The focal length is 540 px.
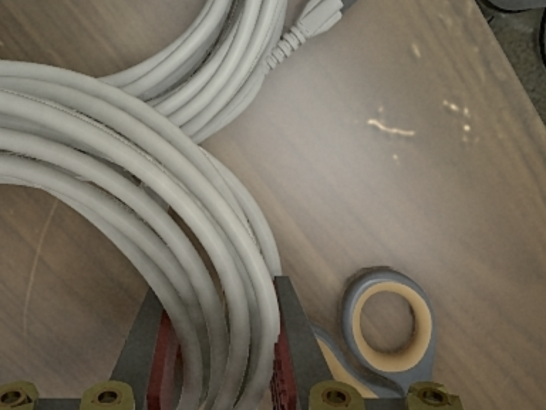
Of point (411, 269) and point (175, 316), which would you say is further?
point (411, 269)

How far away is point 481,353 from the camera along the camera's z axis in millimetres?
268

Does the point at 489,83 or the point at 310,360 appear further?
the point at 489,83

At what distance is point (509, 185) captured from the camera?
249mm

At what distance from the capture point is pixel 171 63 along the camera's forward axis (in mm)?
185

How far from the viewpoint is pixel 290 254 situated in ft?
0.796

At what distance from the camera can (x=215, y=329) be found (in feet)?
0.461

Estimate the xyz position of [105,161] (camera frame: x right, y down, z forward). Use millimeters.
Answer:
(-45, -12, 143)

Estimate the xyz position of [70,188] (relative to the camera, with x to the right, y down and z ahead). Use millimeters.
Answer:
(-50, -4, 128)

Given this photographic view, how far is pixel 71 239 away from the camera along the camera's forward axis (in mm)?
227

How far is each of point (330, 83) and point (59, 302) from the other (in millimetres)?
152

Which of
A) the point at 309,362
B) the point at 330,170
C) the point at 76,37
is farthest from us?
the point at 330,170

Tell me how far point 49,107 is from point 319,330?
15.8cm

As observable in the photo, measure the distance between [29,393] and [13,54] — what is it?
5.97 inches

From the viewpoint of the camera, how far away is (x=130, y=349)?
0.128 meters

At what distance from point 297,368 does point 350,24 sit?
14.9 centimetres

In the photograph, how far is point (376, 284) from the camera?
9.41 inches

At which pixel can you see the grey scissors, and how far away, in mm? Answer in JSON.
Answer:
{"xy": [393, 366], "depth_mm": 250}
